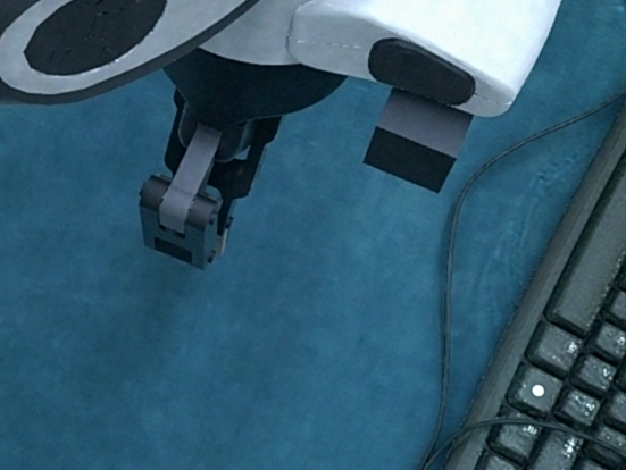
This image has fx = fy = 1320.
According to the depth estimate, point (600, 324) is 0.642 meters from the camera.
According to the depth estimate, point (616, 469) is 0.615 meters from the camera.
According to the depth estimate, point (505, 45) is 0.372 meters from the camera.
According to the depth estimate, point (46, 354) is 0.628 meters from the camera.
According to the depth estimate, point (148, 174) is 0.671 meters from the camera.
